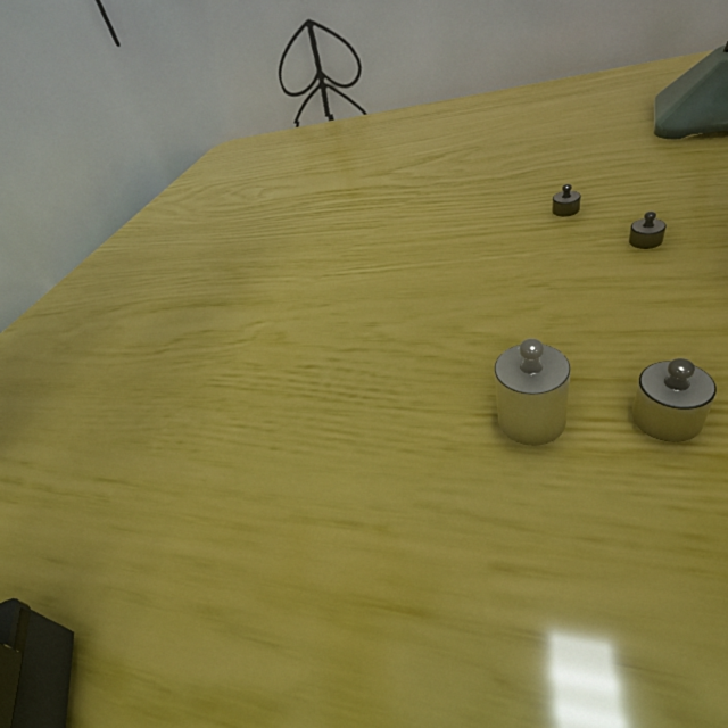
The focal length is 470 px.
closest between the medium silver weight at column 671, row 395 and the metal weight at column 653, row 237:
medium silver weight
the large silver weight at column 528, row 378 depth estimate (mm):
148
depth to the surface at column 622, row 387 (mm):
170
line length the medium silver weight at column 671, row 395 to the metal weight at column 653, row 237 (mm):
110
